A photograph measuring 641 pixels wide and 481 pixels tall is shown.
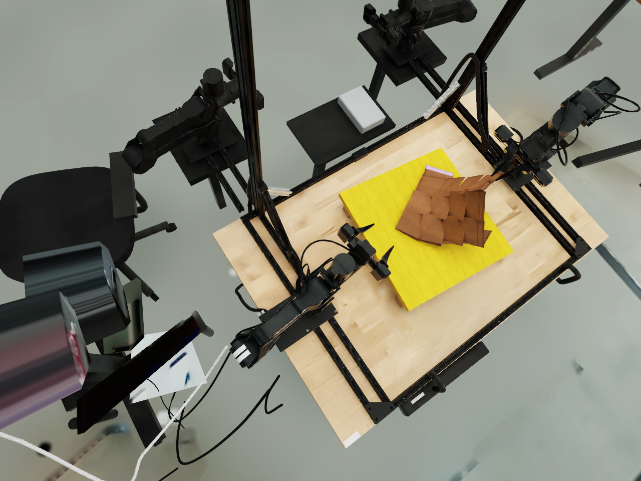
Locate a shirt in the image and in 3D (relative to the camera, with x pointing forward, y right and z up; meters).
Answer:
(434,223), at (1.177, 0.355, 0.052)

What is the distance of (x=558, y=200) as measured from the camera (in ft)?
4.740

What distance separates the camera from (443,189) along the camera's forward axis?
1.200 meters

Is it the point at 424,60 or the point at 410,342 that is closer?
the point at 410,342

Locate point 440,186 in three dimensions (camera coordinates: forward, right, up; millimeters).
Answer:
(1223, 388, 176)

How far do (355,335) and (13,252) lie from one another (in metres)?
1.311

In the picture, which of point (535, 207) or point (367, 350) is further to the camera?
point (535, 207)

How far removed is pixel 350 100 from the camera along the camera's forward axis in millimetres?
1458

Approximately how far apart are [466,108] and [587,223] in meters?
0.640

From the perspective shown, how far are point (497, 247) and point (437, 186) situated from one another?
0.279 metres

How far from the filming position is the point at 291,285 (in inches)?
47.38

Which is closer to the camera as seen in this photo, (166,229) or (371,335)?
(371,335)

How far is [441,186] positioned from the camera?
1220 millimetres

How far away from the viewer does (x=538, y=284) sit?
1.298 meters

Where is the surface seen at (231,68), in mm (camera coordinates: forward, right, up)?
(1242, -294, 565)

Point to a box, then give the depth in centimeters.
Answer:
(354, 106), 145.1 centimeters

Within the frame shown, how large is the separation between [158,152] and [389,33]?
919 mm

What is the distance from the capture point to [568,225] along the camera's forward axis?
1.390 metres

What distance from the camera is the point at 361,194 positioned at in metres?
1.244
